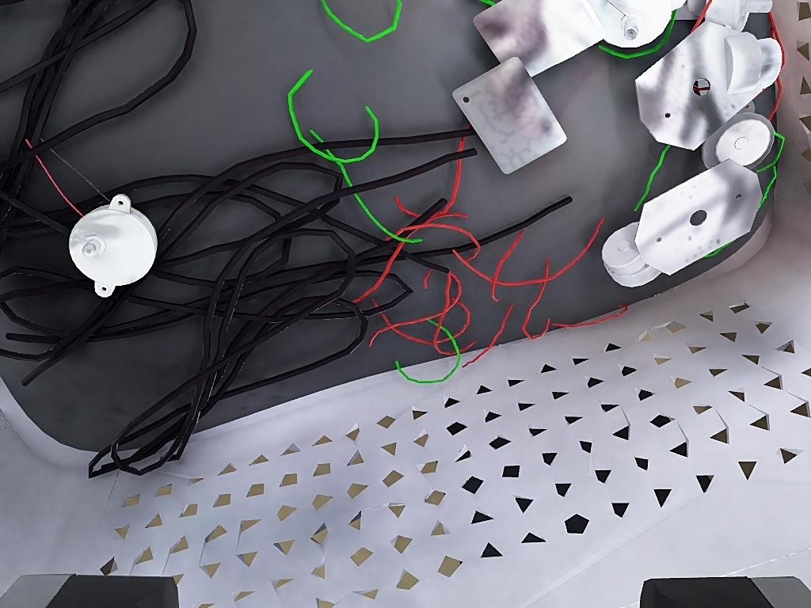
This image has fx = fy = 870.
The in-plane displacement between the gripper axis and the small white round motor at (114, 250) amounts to 12.4 cm left and 0.5 cm up.
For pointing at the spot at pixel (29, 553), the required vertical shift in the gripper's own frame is down.
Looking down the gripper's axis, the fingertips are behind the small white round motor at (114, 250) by 28.7 cm.
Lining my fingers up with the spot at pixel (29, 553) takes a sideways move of 19.6 cm left.
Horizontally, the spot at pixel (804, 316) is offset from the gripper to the right.
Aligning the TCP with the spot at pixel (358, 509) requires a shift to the left.
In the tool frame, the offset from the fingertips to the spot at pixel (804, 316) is 20.4 cm right, 3.8 cm down and 35.5 cm forward.
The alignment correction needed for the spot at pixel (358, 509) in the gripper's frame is 2.3 cm left and 12.8 cm down.
